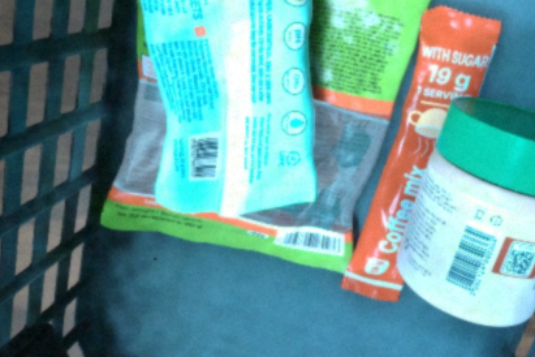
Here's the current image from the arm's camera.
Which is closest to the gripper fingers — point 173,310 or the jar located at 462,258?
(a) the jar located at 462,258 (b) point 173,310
(a) the jar located at 462,258

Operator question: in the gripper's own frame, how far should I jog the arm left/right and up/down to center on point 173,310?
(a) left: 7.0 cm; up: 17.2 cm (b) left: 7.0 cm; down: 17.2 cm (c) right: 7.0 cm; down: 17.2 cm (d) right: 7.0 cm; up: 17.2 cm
(b) left: 7.0 cm; down: 17.2 cm

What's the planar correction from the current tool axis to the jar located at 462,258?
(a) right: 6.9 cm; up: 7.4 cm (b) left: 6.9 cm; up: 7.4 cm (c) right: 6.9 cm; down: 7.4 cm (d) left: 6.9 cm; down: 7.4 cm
(c) right: 6.9 cm; down: 7.4 cm

